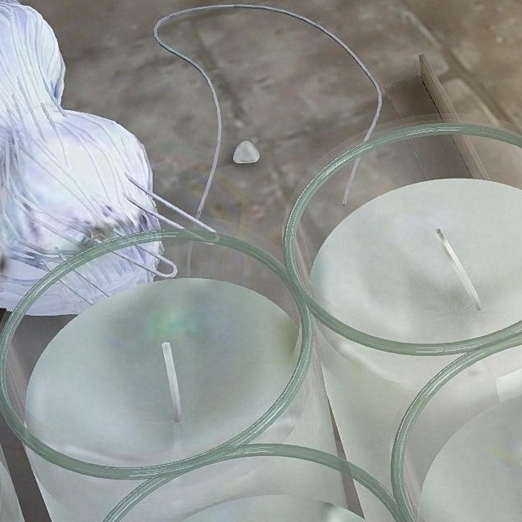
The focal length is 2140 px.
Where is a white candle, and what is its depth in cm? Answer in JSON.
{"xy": [127, 374], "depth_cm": 55.3}
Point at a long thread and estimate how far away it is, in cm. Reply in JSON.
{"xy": [307, 19], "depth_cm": 82.1}
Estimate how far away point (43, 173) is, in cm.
71.3
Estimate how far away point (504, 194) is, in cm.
57.2
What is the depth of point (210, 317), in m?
0.557
